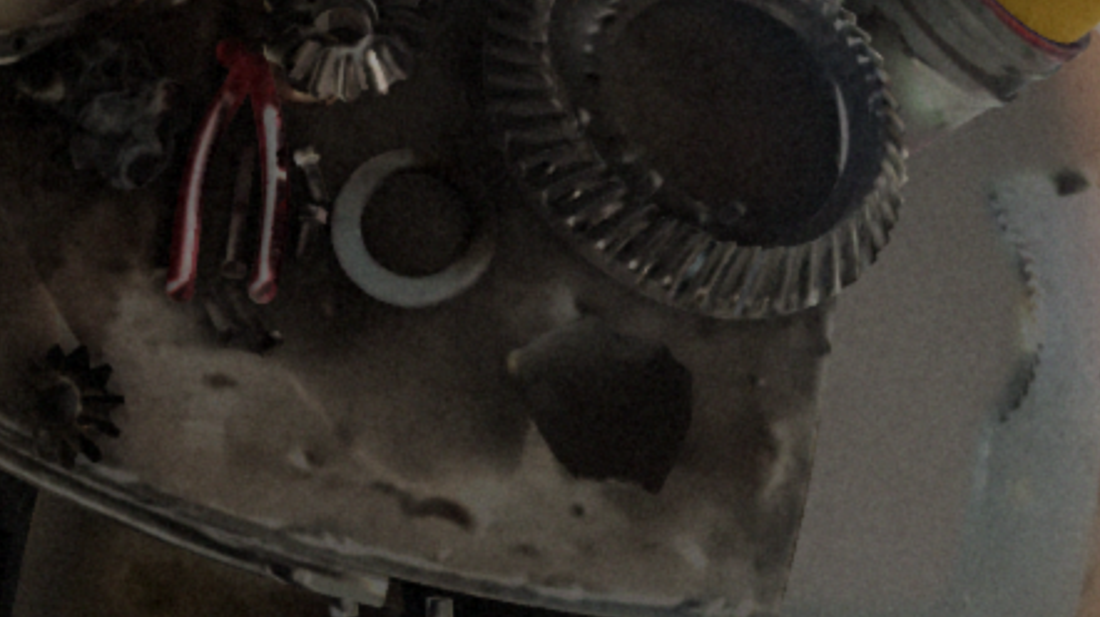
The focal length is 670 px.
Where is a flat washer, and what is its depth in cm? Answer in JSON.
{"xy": [449, 282], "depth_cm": 32.8}
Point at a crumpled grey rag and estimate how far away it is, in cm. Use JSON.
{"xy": [108, 128], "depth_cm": 30.2}
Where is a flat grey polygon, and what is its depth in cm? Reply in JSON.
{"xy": [566, 391], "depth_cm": 31.8}
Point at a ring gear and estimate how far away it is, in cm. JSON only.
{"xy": [849, 227], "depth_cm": 34.6}
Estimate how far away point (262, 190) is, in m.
0.319
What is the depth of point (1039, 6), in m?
0.534
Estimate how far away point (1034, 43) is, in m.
0.562
